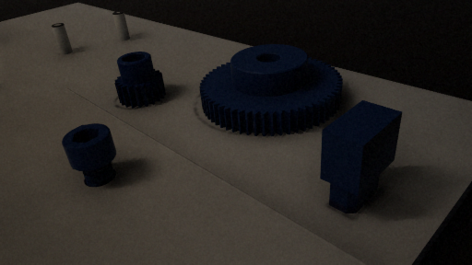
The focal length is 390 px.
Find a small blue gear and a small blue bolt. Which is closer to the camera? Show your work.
Small blue gear: pixel (138, 69), depth ≈ 17.4 cm
Small blue bolt: pixel (82, 155), depth ≈ 10.3 cm
Depths: 10.3 < 17.4
Closer to the camera: small blue bolt
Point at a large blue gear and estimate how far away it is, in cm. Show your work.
Position in the image: (290, 77)
Opposite edges: (200, 90), (342, 90)
Size in the image = 342 - 200 = 142 px
Real size ≈ 6.0 cm
Depth = focal length · real size / size in the image = 390 · 6.0 / 142 = 16.5 cm
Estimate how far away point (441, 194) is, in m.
0.115
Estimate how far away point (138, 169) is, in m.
0.115
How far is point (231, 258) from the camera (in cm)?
8.5
